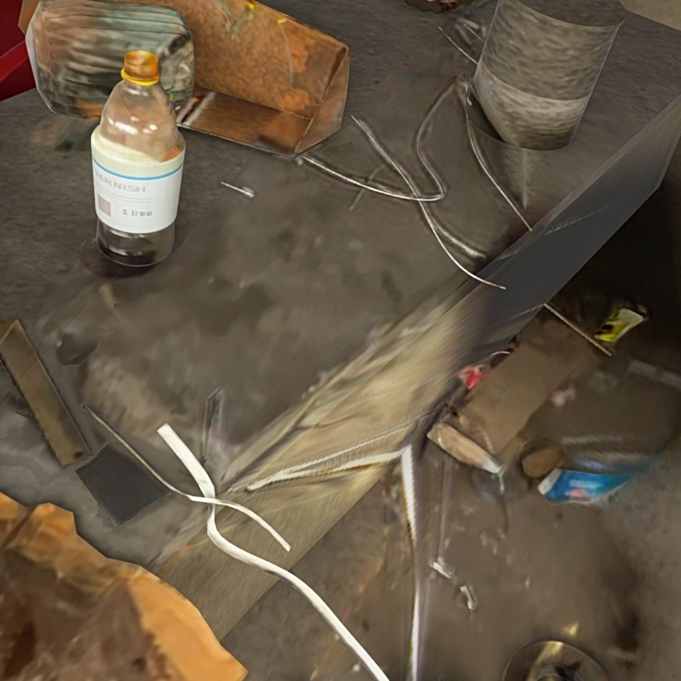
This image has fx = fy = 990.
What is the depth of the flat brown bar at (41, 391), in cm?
96.0
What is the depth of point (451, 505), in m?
1.275
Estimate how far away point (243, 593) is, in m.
1.057
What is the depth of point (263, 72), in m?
1.348
